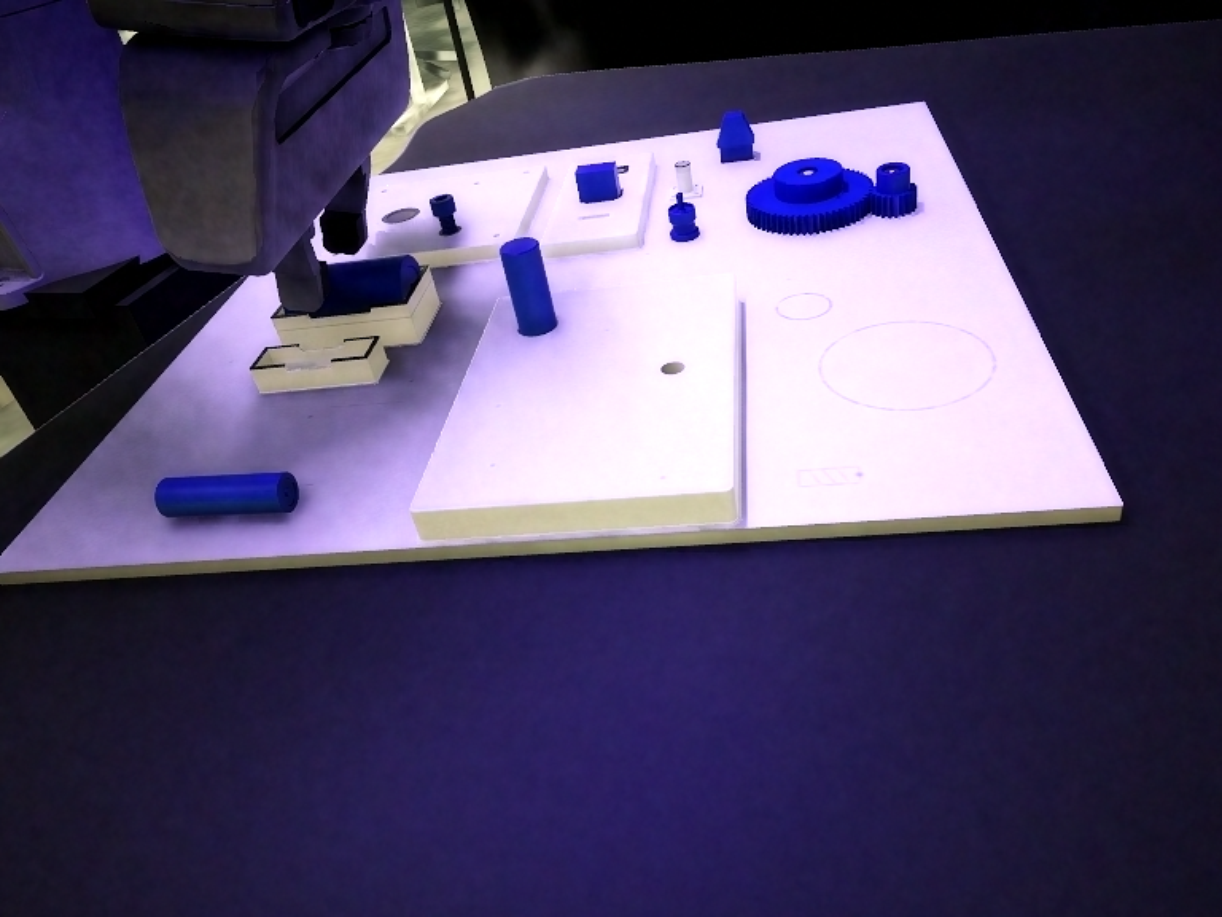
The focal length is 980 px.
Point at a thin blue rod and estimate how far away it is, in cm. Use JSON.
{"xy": [175, 499], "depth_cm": 35.1}
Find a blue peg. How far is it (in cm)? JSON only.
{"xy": [519, 250], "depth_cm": 38.2}
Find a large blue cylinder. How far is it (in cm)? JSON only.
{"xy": [381, 288], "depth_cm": 43.5}
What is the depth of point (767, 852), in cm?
22.2
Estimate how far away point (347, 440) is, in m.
0.386
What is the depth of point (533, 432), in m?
0.342
